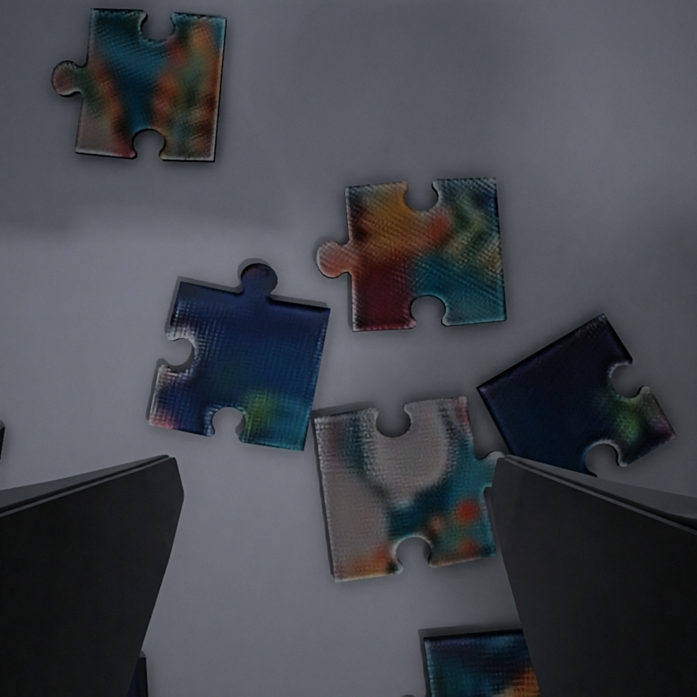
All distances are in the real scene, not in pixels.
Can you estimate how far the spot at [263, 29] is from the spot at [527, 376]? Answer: around 13.7 cm
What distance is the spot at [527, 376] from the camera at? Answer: around 19.8 cm
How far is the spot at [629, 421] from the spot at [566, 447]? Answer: around 2.0 cm
